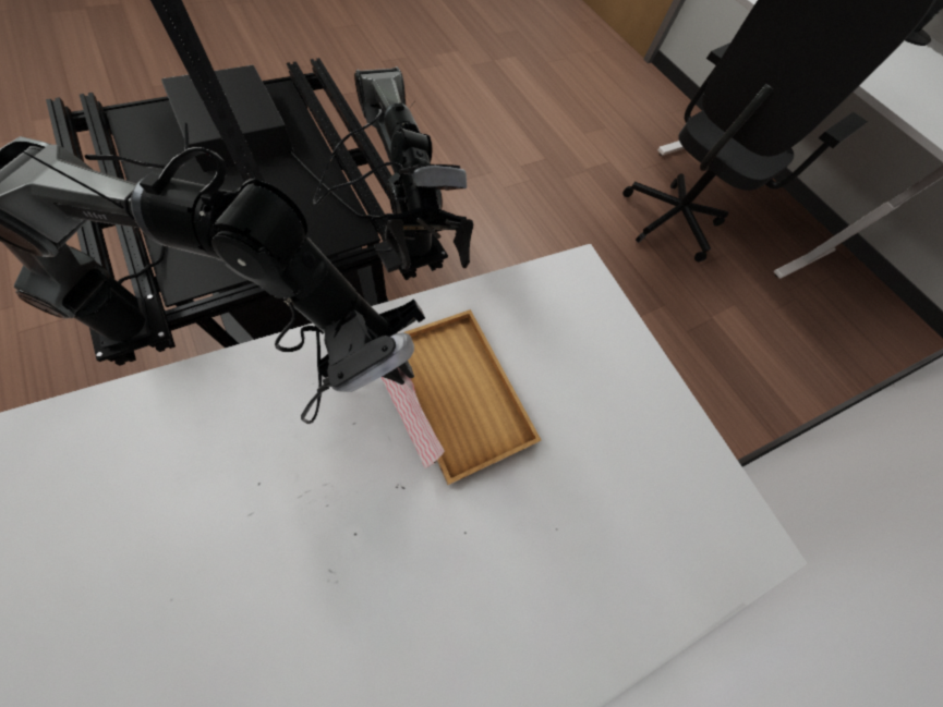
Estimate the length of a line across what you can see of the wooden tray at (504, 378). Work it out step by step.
Real size ~ 30.5 cm
Opposite edges: (469, 313), (537, 440)
Apparent size = sqrt((537 - 469)**2 + (440 - 313)**2) = 144 px
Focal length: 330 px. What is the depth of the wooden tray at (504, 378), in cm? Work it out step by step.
Distance = focal length * real size / apparent size = 330 * 30.5 / 144 = 69.9 cm
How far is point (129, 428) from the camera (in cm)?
59.2
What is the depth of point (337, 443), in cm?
62.3
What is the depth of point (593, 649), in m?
0.553
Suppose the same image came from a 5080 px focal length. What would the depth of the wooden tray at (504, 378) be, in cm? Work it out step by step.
Distance = focal length * real size / apparent size = 5080 * 30.5 / 144 = 1076.0 cm
